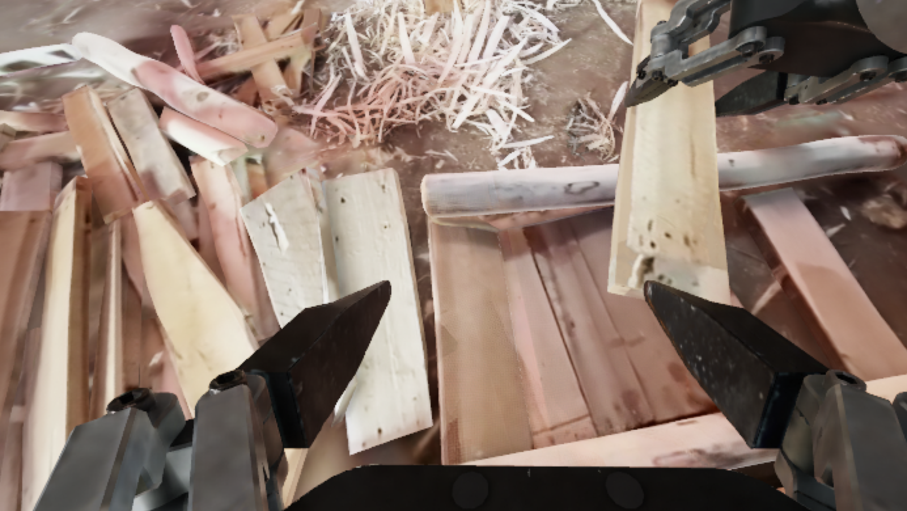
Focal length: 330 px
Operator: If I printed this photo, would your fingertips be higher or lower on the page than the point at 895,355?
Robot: higher
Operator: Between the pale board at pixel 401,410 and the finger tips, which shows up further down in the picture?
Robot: the pale board at pixel 401,410
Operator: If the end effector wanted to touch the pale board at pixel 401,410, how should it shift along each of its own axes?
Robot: left: 3.7 in / down: 6.7 in / forward: 3.9 in
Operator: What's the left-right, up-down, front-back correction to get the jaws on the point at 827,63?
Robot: right: 5.7 in / up: 3.4 in / forward: 1.8 in
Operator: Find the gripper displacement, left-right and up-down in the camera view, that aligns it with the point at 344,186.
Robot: left: 6.2 in / up: 0.3 in
